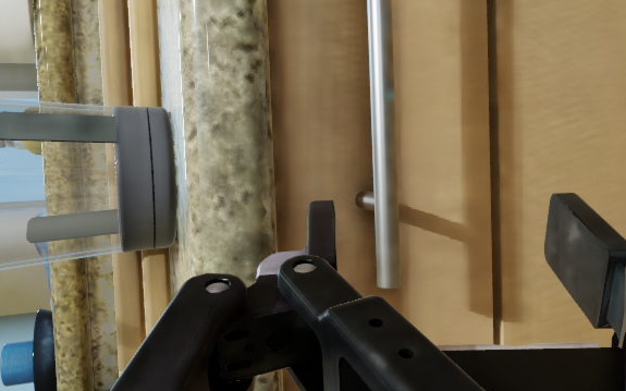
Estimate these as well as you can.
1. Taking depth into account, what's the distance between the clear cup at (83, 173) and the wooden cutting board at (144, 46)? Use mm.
111 millimetres
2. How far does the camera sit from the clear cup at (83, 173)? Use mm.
254 millimetres
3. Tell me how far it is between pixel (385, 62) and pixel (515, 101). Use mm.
96 millimetres
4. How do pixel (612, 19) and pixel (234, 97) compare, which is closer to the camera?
pixel (234, 97)
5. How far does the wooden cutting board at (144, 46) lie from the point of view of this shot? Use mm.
332 millimetres
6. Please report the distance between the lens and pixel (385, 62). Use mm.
242 millimetres
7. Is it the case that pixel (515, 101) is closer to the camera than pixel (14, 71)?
yes
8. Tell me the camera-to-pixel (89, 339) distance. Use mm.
672 millimetres
